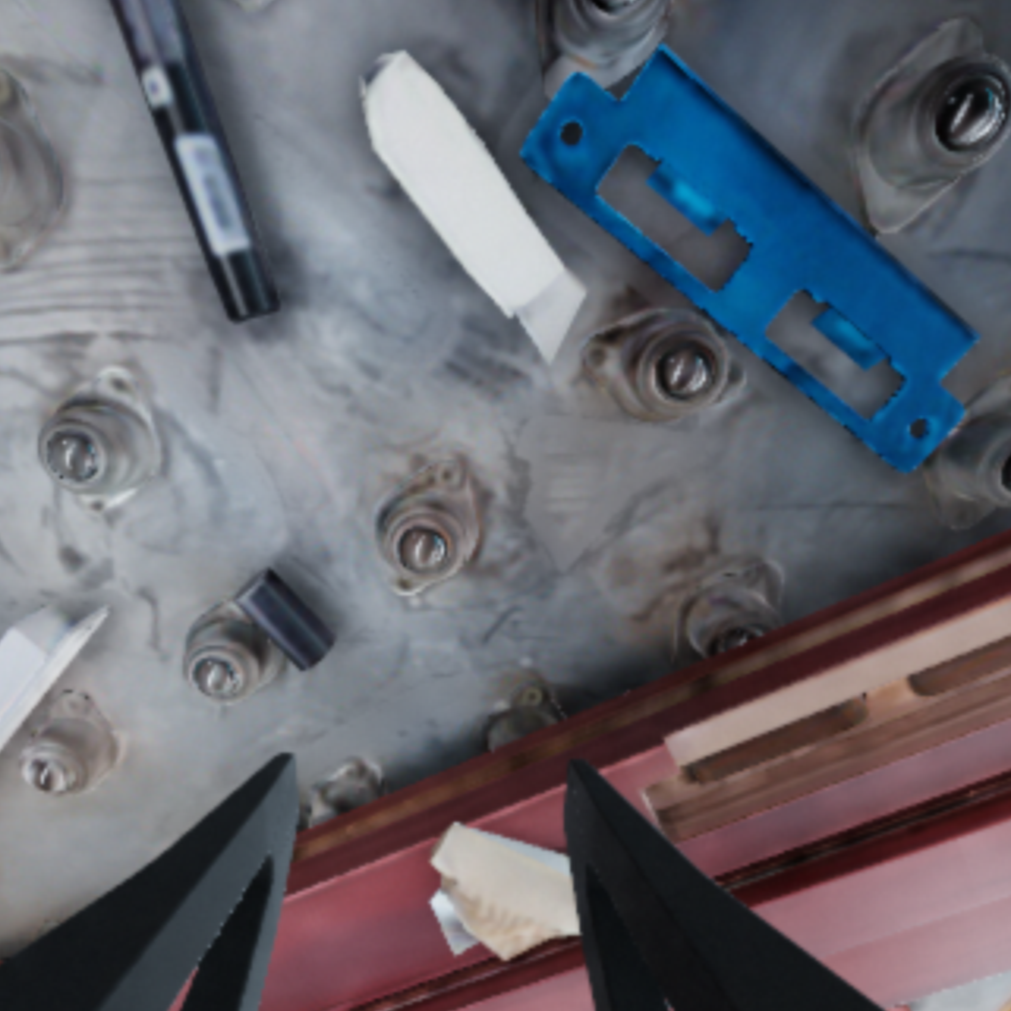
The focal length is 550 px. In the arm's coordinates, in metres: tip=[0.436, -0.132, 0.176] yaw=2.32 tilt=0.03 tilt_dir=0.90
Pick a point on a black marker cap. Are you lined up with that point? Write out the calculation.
Black marker cap: at (288, 612)
Spot straight below the gripper: (435, 575)
Offset right in the picture: about -0.044 m
Offset up in the picture: about -0.008 m
Picture right, in the arm's axes = (cos(yaw), sin(yaw)) = (cos(2.32), sin(2.32)) = (-0.681, 0.732)
Picture up, in the arm's axes = (-sin(yaw), cos(yaw)) = (-0.732, -0.681)
Move = offset right * picture right + offset up * picture up = -0.044 * (-0.681, 0.732) + (-0.008) * (-0.732, -0.681) = (0.036, -0.027) m
New position = tip + move = (0.436, -0.132) + (0.036, -0.027) = (0.472, -0.159) m
Length of the move = sqrt(0.036^2 + (-0.027)^2) = 0.045 m
Lined up (within 0.02 m)? 0.045 >= 0.02, so no
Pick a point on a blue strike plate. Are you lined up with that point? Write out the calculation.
Blue strike plate: at (886, 297)
Spot straight below the gripper: (435, 575)
Offset right in the picture: about 0.118 m
Offset up in the picture: about 0.084 m
Picture right, in the arm's axes = (cos(yaw), sin(yaw)) = (cos(2.32), sin(2.32)) = (-0.681, 0.732)
Picture up, in the arm's axes = (-sin(yaw), cos(yaw)) = (-0.732, -0.681)
Move = offset right * picture right + offset up * picture up = 0.118 * (-0.681, 0.732) + 0.084 * (-0.732, -0.681) = (-0.142, 0.029) m
New position = tip + move = (0.436, -0.132) + (-0.142, 0.029) = (0.294, -0.103) m
Length of the move = sqrt((-0.142)^2 + 0.029^2) = 0.145 m
Lined up (within 0.02 m)? 0.145 >= 0.02, so no
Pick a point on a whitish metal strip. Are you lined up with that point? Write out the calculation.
Whitish metal strip: at (14, 697)
Spot straight below the gripper: (435, 575)
Offset right in the picture: about -0.132 m
Offset up in the picture: about -0.037 m
Picture right, in the arm's axes = (cos(yaw), sin(yaw)) = (cos(2.32), sin(2.32)) = (-0.681, 0.732)
Picture up, in the arm's axes = (-sin(yaw), cos(yaw)) = (-0.732, -0.681)
Move = offset right * picture right + offset up * picture up = -0.132 * (-0.681, 0.732) + (-0.037) * (-0.732, -0.681) = (0.117, -0.071) m
New position = tip + move = (0.436, -0.132) + (0.117, -0.071) = (0.553, -0.203) m
Length of the move = sqrt(0.117^2 + (-0.071)^2) = 0.137 m
Lined up (within 0.02 m)? 0.137 >= 0.02, so no
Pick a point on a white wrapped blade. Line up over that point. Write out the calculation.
White wrapped blade: at (489, 231)
Spot straight below the gripper: (435, 575)
Offset right in the picture: about 0.013 m
Offset up in the picture: about 0.099 m
Picture right, in the arm's axes = (cos(yaw), sin(yaw)) = (cos(2.32), sin(2.32)) = (-0.681, 0.732)
Picture up, in the arm's axes = (-sin(yaw), cos(yaw)) = (-0.732, -0.681)
Move = offset right * picture right + offset up * picture up = 0.013 * (-0.681, 0.732) + 0.099 * (-0.732, -0.681) = (-0.081, -0.058) m
New position = tip + move = (0.436, -0.132) + (-0.081, -0.058) = (0.355, -0.190) m
Length of the move = sqrt((-0.081)^2 + (-0.058)^2) = 0.100 m
Already lined up (within 0.02 m)? 0.100 >= 0.02, so no
